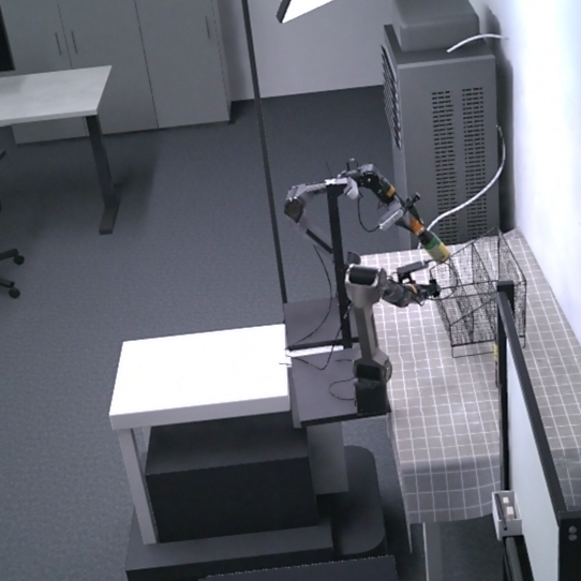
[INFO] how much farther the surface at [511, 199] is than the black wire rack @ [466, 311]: 0.74 meters
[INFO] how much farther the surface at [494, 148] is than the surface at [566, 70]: 0.82 meters
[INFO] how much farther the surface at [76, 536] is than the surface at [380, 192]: 0.59 meters
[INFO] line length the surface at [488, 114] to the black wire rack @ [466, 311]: 0.85 meters
